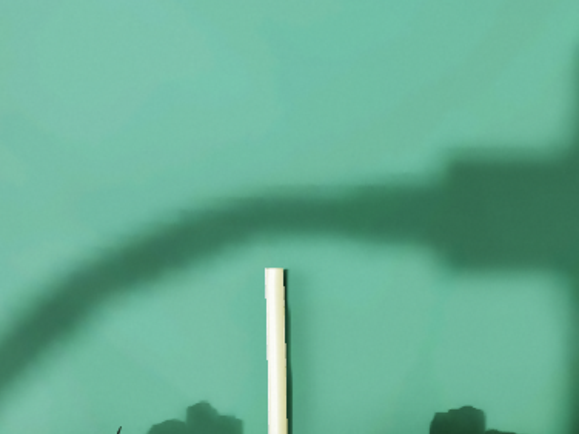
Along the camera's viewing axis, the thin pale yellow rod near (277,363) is 10.7 centimeters out.
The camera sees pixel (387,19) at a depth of 11.1 centimeters.
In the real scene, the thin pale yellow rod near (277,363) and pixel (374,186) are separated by 2.2 centimeters, point to point.
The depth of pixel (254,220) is 11.0 centimeters.
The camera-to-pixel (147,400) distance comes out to 11.0 centimeters.
